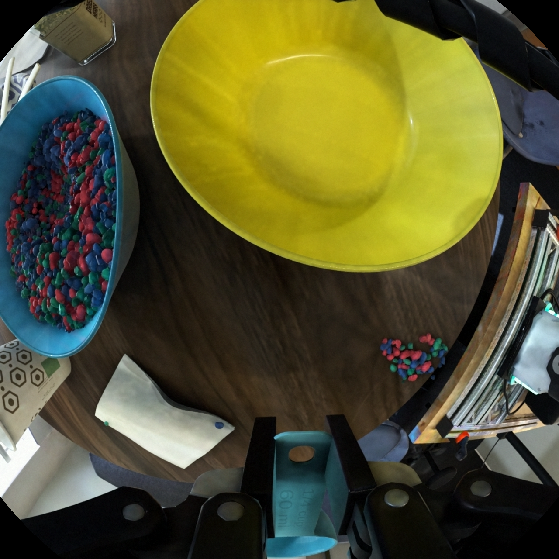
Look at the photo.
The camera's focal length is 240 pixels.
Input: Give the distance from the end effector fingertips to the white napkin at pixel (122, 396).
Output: 7.7 inches.
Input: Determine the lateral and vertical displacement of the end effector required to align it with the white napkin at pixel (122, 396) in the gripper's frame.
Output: 6.1 inches left; 2.0 inches down.
